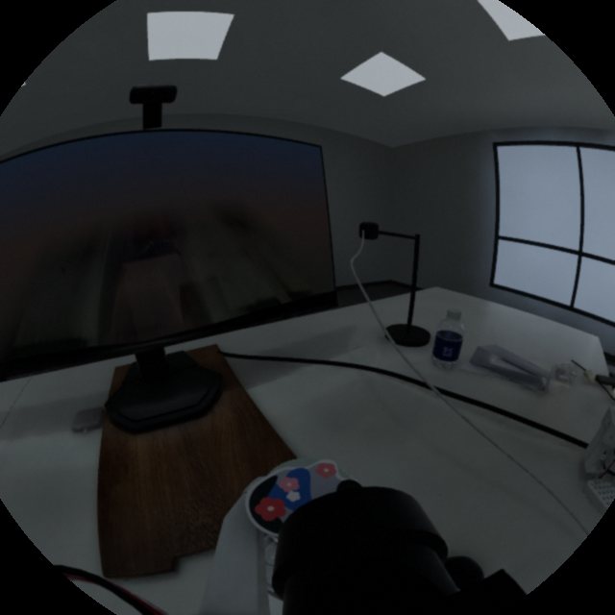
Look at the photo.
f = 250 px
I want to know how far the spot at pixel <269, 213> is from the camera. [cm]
That's 38.7 centimetres.

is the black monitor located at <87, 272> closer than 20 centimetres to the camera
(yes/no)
no

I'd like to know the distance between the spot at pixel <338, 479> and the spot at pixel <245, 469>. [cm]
About 22.9 centimetres, straight-line.

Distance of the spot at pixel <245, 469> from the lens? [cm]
It's 23.6 centimetres away.

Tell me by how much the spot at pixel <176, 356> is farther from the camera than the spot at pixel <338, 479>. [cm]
It's 39.5 centimetres farther away.

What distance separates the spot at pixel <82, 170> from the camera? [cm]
Estimated at 20.8 centimetres.

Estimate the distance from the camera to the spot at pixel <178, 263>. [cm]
It's roughly 31.6 centimetres from the lens.

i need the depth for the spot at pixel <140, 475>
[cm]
It's about 19.9 centimetres away.

